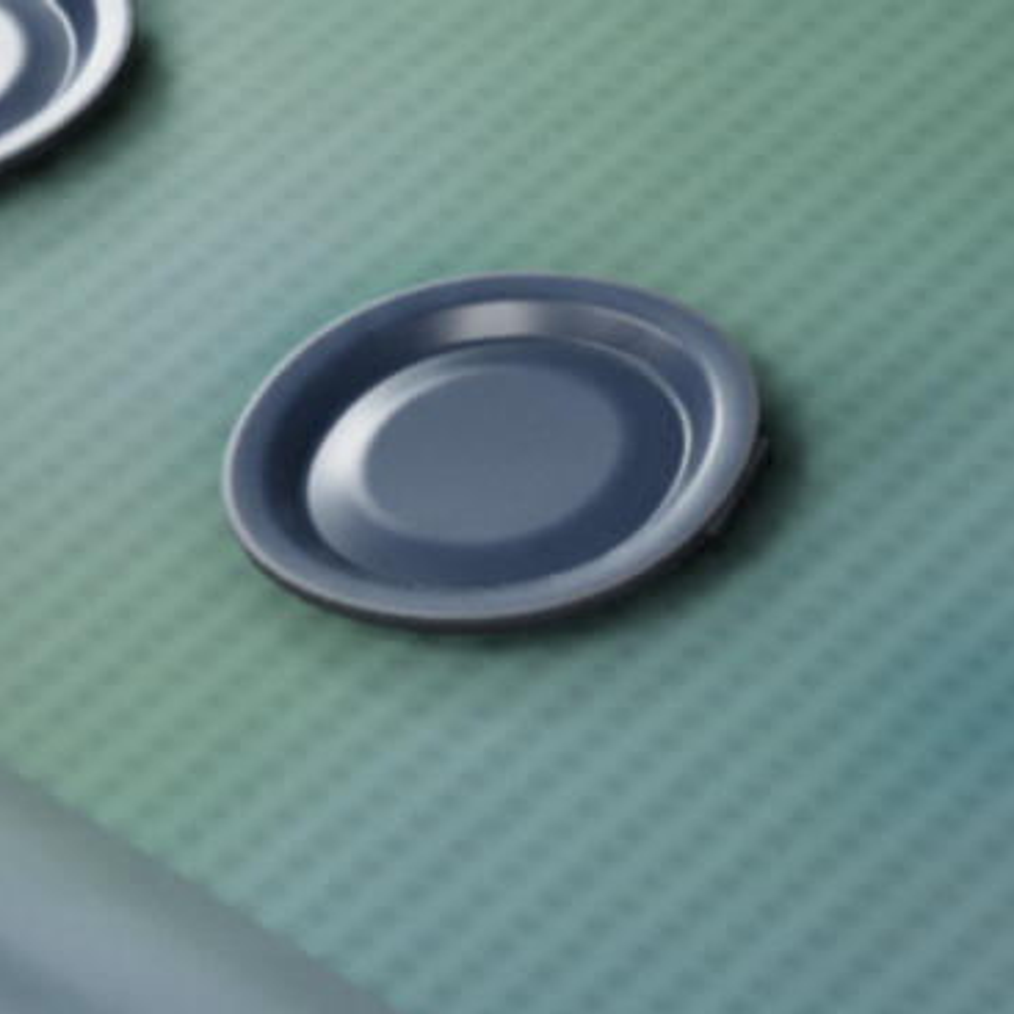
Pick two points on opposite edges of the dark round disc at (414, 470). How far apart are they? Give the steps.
True span ≈ 6.8 cm
Opposite edges: (226, 515), (759, 389)
Span in pixels = sqrt((759 - 226)^2 + (515 - 389)^2) = 548 px
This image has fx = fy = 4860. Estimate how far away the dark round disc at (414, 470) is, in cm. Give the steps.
Depth = focal length * true span / span in pixels = 4860 * 6.8 / 548 = 60.3 cm
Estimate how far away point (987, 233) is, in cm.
63.1
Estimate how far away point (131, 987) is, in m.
0.543
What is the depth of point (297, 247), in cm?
65.1
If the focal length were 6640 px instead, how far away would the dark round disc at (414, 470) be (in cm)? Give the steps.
Depth = focal length * true span / span in pixels = 6640 * 6.8 / 548 = 82.4 cm
